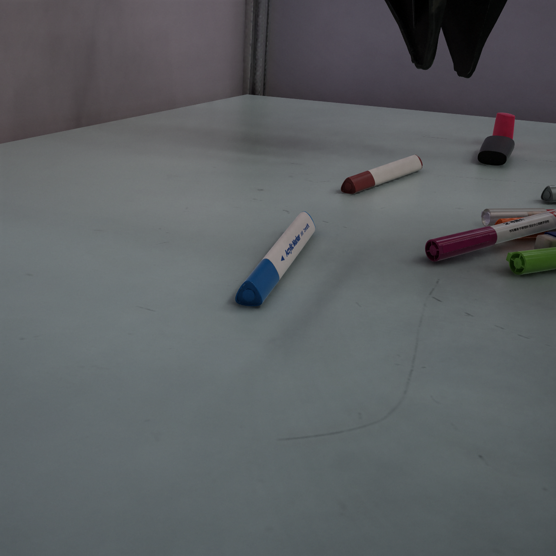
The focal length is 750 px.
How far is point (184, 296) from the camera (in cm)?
31.9
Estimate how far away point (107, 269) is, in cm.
34.7
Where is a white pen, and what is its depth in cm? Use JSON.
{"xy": [302, 232], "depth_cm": 39.1}
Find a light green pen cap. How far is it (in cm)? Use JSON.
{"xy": [534, 260], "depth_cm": 36.6}
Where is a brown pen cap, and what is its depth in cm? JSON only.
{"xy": [362, 184], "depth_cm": 52.4}
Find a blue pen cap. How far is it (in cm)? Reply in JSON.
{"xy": [257, 285], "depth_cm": 31.0}
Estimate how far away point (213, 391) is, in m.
0.241
